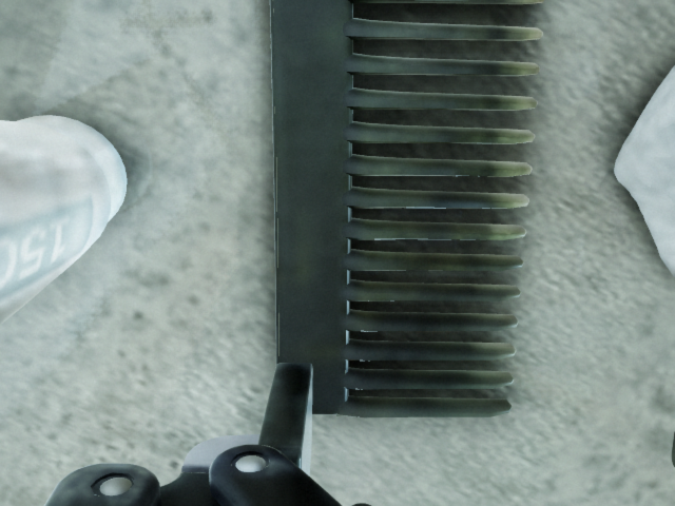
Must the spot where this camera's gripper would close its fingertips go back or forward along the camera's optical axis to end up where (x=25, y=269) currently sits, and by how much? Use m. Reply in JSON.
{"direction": "back", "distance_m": 0.032}

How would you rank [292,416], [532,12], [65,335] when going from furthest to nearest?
[65,335]
[532,12]
[292,416]

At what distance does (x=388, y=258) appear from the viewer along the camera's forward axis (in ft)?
0.638

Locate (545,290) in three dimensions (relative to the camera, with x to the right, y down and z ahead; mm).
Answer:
(54, 10, 203)

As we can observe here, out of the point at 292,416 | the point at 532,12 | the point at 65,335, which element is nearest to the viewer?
the point at 292,416

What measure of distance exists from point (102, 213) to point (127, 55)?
1.72 inches

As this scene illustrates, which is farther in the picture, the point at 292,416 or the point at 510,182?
the point at 510,182

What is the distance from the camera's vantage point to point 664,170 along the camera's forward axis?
177 mm

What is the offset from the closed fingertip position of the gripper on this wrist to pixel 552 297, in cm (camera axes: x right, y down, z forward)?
(2.4, -1.8, 3.4)

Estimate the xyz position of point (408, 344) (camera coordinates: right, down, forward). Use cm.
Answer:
(1.9, 2.4, 20.4)

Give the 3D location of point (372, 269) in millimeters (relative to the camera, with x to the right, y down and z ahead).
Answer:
(9, 4, 194)

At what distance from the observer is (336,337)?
7.93 inches

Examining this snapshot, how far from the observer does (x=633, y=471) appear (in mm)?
218

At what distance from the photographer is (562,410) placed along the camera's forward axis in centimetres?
21.3

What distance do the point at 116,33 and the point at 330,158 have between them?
0.059 m

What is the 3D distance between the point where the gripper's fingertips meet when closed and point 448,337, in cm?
3.8

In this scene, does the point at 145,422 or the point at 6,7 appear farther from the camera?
the point at 145,422

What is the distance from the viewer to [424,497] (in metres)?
0.220

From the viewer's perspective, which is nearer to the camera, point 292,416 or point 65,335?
point 292,416

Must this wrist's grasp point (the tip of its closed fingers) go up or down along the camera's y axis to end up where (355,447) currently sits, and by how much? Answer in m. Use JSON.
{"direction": "down", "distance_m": 0.025}

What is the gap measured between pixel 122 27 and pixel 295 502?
0.419 feet

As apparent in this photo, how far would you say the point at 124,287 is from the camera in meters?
0.204

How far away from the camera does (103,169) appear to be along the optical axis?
0.176 m

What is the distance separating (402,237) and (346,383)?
42 millimetres

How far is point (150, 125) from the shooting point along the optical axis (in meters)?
0.192

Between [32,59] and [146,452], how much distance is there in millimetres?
109
